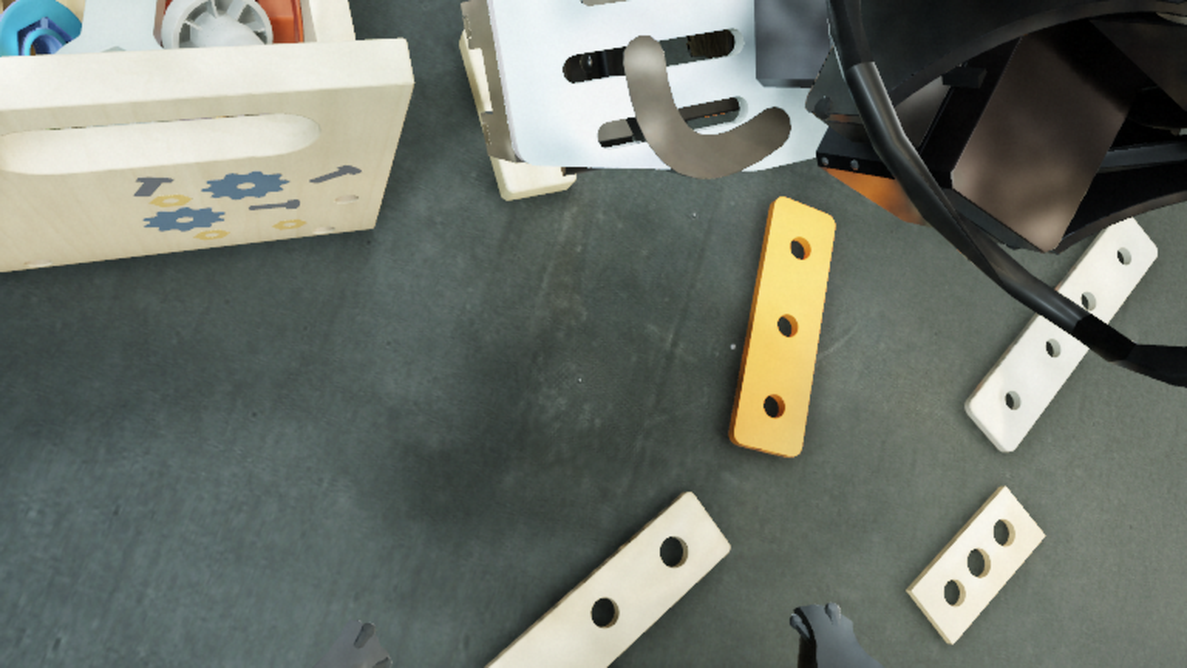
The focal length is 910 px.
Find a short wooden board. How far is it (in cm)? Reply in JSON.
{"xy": [932, 602], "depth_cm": 38.3}
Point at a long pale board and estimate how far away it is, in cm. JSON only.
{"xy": [1028, 364], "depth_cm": 42.2}
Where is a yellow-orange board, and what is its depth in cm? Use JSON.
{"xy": [795, 356], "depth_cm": 38.3}
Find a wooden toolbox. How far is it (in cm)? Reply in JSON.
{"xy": [218, 170], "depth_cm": 25.3}
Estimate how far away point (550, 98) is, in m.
0.193
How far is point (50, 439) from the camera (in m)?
0.296
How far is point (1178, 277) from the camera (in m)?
0.471
